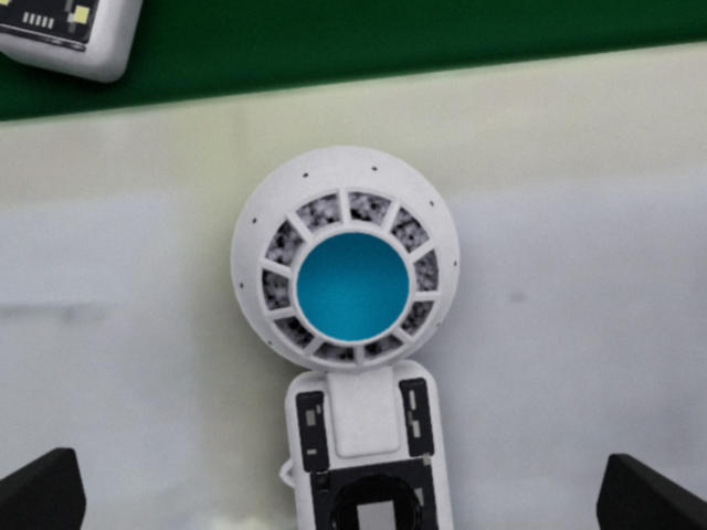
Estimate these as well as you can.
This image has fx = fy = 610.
<question>What's the depth of the white handheld fan at (x=369, y=459) in this frame?
A. 17.1 cm B. 37.5 cm</question>
<answer>A. 17.1 cm</answer>
<question>How far back from the lens is point (x=253, y=353)?
A. 20.6 cm B. 9.9 cm C. 29.9 cm D. 14.3 cm</question>
<answer>A. 20.6 cm</answer>
<question>I want to know how far point (x=502, y=453) is from the camera.
A. 13.1 cm B. 20.6 cm C. 8.3 cm</question>
<answer>B. 20.6 cm</answer>
<question>Which of these is closer to the viewer: point (x=452, y=275) or point (x=475, y=297)?
A. point (x=452, y=275) B. point (x=475, y=297)</question>
<answer>A. point (x=452, y=275)</answer>
<question>How far do you reckon point (x=452, y=275) is from point (x=478, y=499)?
A. 14.4 cm B. 8.8 cm C. 23.7 cm D. 5.3 cm</question>
<answer>B. 8.8 cm</answer>
<question>What distance separates point (x=421, y=124) from the camera?
A. 35.6 cm B. 21.7 cm</question>
<answer>B. 21.7 cm</answer>
<question>For the log: distance between the white handheld fan at (x=369, y=459) and point (x=475, y=297)?
A. 7.0 cm B. 11.1 cm C. 17.7 cm D. 28.1 cm</question>
<answer>A. 7.0 cm</answer>
<question>Camera-to-point (x=478, y=499) range?
A. 36.5 cm B. 20.4 cm C. 11.4 cm</question>
<answer>B. 20.4 cm</answer>
